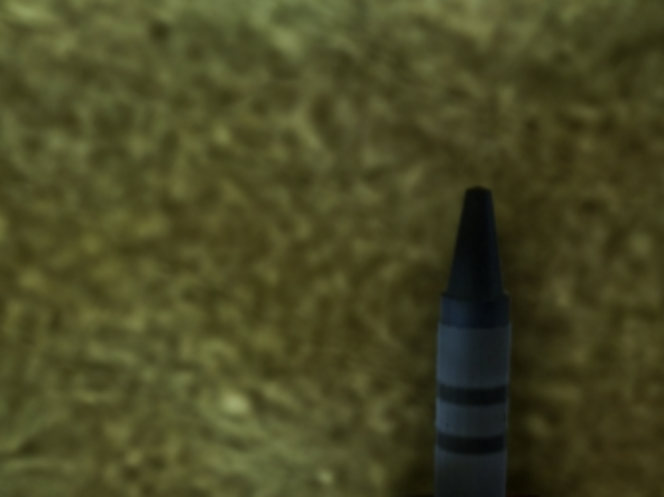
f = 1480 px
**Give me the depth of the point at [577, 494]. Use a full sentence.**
From the viewpoint of this photo, the point at [577, 494] is 17.0 cm away.

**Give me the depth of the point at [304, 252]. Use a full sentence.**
From the viewpoint of this photo, the point at [304, 252] is 16.3 cm away.

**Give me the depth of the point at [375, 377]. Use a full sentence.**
From the viewpoint of this photo, the point at [375, 377] is 16.7 cm away.

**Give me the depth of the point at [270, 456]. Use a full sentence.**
From the viewpoint of this photo, the point at [270, 456] is 16.8 cm away.

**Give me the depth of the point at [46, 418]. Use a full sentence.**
From the viewpoint of this photo, the point at [46, 418] is 16.4 cm away.

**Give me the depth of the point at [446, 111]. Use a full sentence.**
From the viewpoint of this photo, the point at [446, 111] is 16.1 cm away.

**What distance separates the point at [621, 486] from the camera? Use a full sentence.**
From the lens, the point at [621, 486] is about 17.0 cm away.

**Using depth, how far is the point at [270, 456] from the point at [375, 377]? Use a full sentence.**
The real-world distance between the point at [270, 456] and the point at [375, 377] is approximately 1.5 cm.

